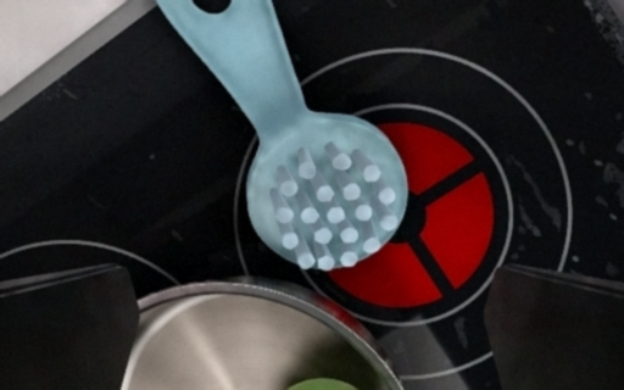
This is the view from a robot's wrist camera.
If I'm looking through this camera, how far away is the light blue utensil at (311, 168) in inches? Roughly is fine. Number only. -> 6
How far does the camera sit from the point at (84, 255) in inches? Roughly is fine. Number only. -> 7
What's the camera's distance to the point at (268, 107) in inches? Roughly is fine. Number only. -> 6
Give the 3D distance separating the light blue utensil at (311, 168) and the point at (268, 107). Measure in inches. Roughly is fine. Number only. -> 1
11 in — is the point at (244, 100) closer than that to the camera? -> Yes
